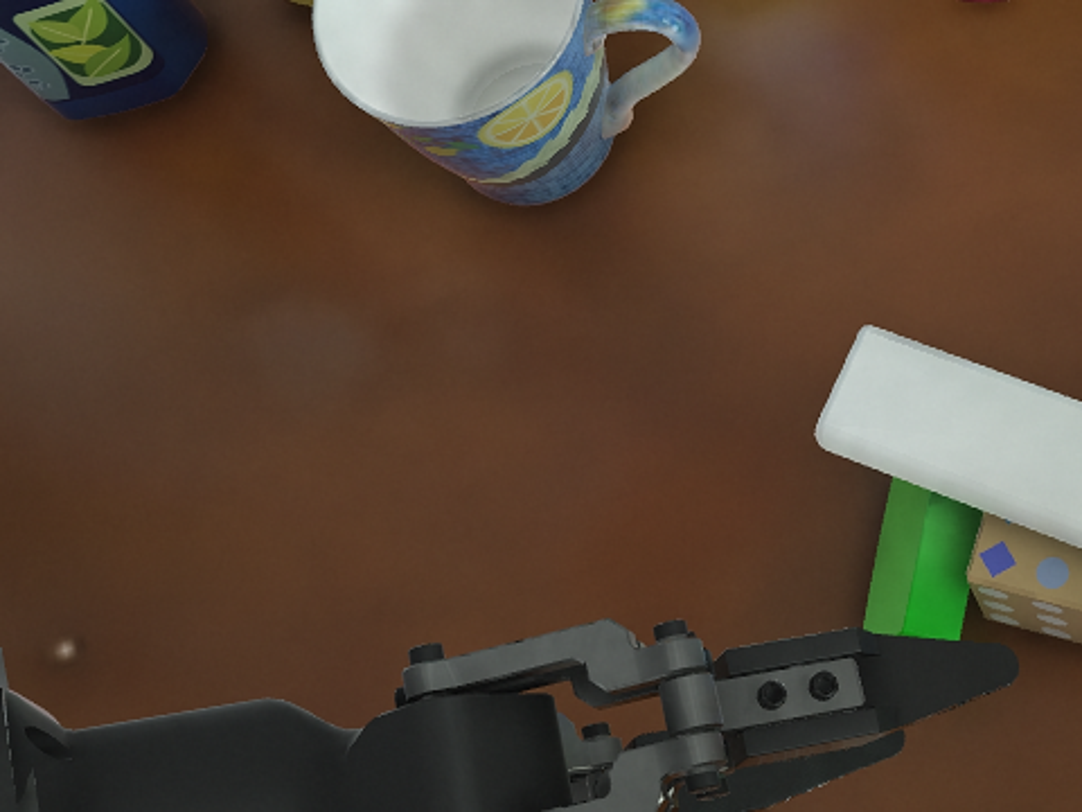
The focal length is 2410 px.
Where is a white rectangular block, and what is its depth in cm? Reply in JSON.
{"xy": [988, 411], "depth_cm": 75.4}
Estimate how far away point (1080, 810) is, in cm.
77.5
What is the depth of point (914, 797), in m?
0.79
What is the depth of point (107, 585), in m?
0.87
